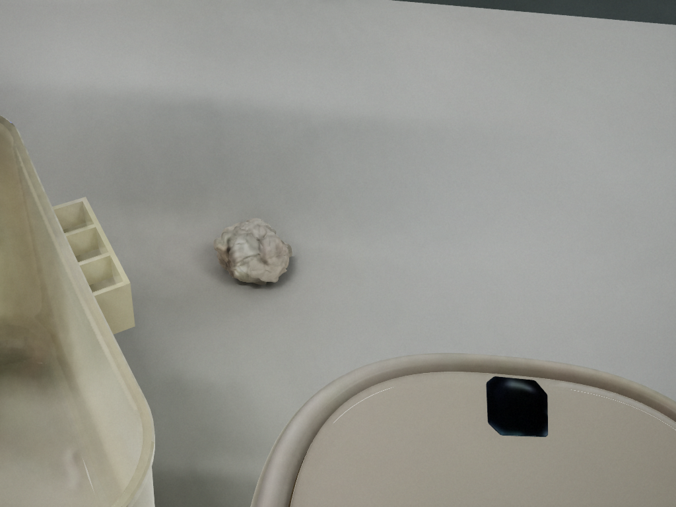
Let me know the depth of the crumpled paper ball seen at <259, 258>. Roughly is fine.
~16 inches.
Is pixel <317, 224> located more distant from the camera compared to pixel <157, 73>?
Nope.
Would pixel <423, 127> be farther from the viewpoint than pixel <180, 380>?
Yep.
